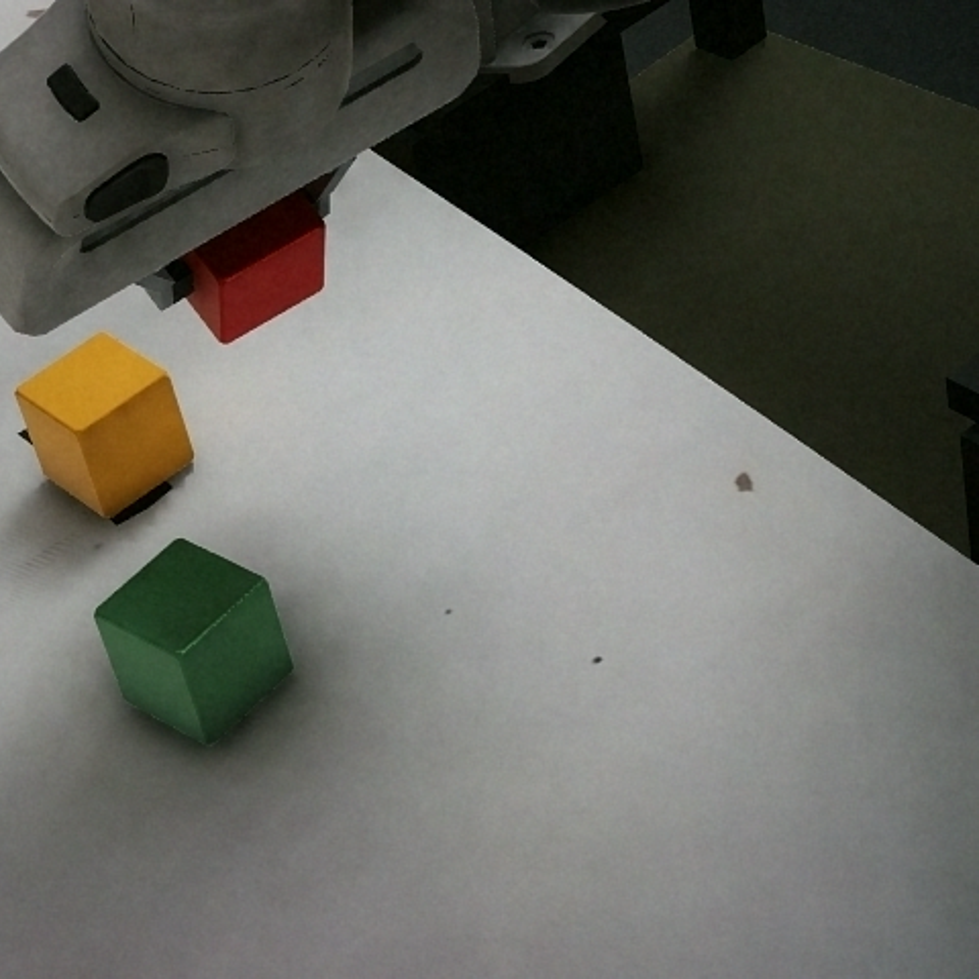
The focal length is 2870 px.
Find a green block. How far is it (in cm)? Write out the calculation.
Location: (156, 639)
Endpoints: (134, 574), (256, 705)
Size in the image = √((256 − 134)² + (705 − 574)²) = 179 px
Physical size ≈ 6.5 cm
Distance from the camera = focal length × physical size / size in the image = 2870 × 6.5 / 179 = 104.2 cm
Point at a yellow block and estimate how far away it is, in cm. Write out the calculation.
Location: (100, 421)
Endpoints: (62, 357), (150, 490)
Size in the image = √((150 − 62)² + (490 − 357)²) = 159 px
Physical size ≈ 6.5 cm
Distance from the camera = focal length × physical size / size in the image = 2870 × 6.5 / 159 = 117.3 cm
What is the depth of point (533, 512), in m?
1.095
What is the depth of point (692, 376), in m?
1.133
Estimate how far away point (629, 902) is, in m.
0.941
